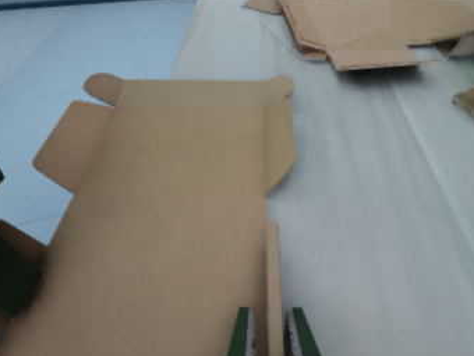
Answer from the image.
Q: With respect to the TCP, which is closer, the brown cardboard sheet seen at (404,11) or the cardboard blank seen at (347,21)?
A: The cardboard blank.
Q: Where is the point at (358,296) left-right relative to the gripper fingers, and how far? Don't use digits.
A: Fifty-three millimetres right.
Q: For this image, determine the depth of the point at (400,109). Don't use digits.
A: Two hundred fifty-nine millimetres.
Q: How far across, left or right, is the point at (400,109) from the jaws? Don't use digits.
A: One hundred thirty-two millimetres right.
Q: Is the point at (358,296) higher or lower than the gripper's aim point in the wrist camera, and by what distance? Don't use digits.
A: Two millimetres up.
